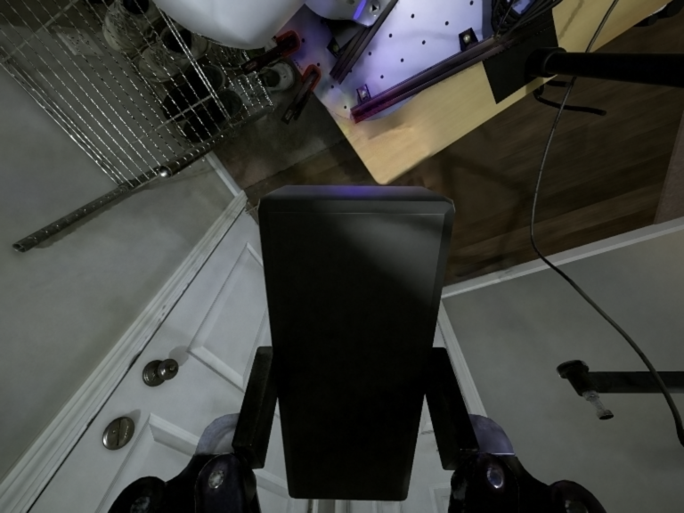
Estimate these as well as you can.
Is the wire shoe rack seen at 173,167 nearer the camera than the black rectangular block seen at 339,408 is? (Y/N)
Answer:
N.
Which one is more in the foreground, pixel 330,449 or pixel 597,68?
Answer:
pixel 330,449
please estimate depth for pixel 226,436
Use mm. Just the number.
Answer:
85
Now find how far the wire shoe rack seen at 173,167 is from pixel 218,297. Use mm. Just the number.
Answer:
693
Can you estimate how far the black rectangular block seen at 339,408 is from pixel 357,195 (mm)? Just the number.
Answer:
89
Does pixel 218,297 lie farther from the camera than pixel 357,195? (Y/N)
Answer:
Y.
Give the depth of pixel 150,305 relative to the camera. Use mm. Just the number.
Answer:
730
